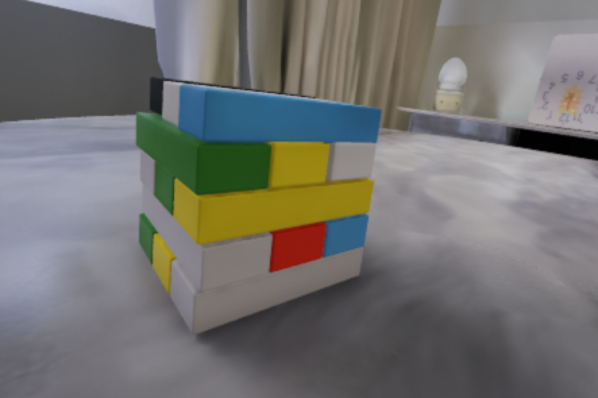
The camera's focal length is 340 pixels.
Set the gripper width for the yellow block near (308, 167): how wide is it? Tell me briefly. Maybe 10 mm.
Let me know the length of the blue block near (261, 112). Tell me briefly. It's about 52 mm long.
Looking at the blue block near (261, 112), how wide is it? Tell me briefly. Somewhere near 10 mm.
Tell me the distance from the camera to the yellow block near (308, 167). Tell me briefly. Around 81 mm.
Estimate the camera's range to the green block near (189, 166). Tell me briefly. Close to 68 mm.
How much distance separates the camera from the white block near (186, 302)? Tell me briefly. 74 mm or so.
